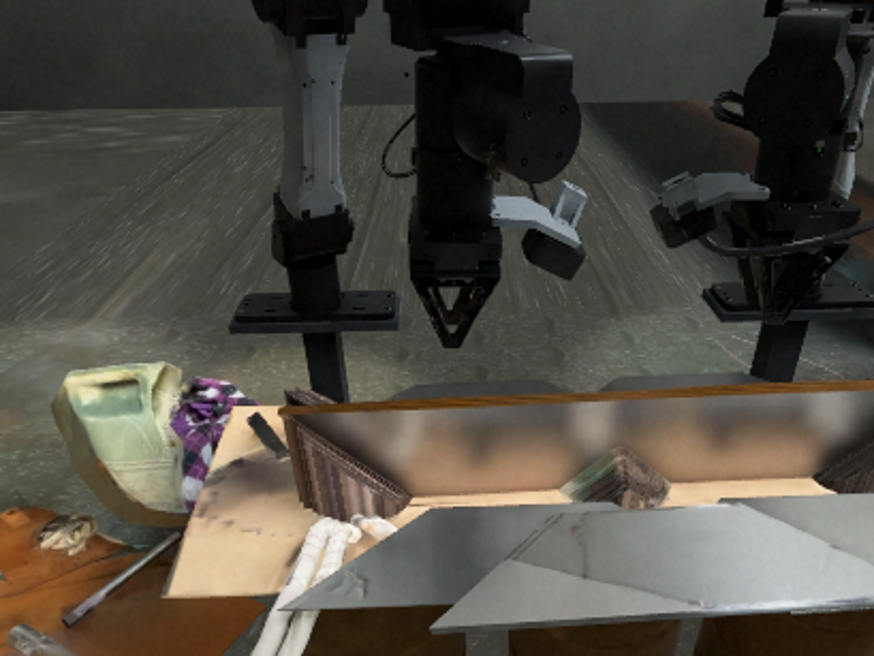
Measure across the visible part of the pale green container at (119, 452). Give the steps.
Actual size ≈ 26.9 cm
Edge pixels: (113, 365), (125, 520)
Size in the image = √((125 - 113)² + (520 - 365)²) = 155 px
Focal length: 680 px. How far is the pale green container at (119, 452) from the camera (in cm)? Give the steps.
Depth = focal length × actual size / size in the image = 680 × 26.9 / 155 = 118.0 cm
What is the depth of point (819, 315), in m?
0.861
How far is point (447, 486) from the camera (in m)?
0.574
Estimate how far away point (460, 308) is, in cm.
57.3
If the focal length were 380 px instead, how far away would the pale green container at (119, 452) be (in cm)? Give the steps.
Depth = focal length × actual size / size in the image = 380 × 26.9 / 155 = 65.9 cm
